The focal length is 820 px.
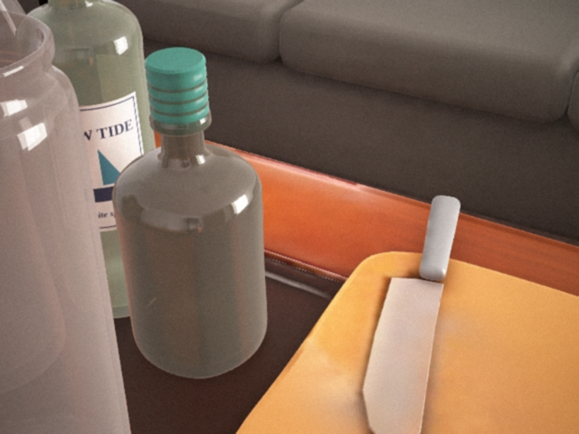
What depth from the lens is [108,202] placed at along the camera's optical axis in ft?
1.74

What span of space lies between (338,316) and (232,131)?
1582 millimetres

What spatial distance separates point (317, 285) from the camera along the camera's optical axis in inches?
24.25

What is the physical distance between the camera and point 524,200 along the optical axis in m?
1.80

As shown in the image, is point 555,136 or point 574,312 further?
point 555,136

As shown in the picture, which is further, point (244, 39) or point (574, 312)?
point (244, 39)

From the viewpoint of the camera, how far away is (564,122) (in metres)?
1.72

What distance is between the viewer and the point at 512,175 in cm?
178.9

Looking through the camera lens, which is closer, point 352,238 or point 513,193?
point 352,238

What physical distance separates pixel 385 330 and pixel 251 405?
10.0cm

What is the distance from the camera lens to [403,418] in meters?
0.47

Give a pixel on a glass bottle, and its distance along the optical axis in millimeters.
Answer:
(184, 304), 499 millimeters

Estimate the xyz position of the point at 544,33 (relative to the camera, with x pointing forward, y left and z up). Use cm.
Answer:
(173.6, -53.9, 39.0)

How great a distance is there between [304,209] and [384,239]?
0.08 metres

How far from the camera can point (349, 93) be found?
1889 millimetres

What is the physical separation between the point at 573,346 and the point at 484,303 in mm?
66

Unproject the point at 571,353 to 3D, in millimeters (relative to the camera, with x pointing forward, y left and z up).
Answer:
(528, -181, -88)

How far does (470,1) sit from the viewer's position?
191.1cm

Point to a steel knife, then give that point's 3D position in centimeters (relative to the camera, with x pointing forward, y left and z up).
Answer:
(397, 372), at (50.6, -6.7, -9.6)
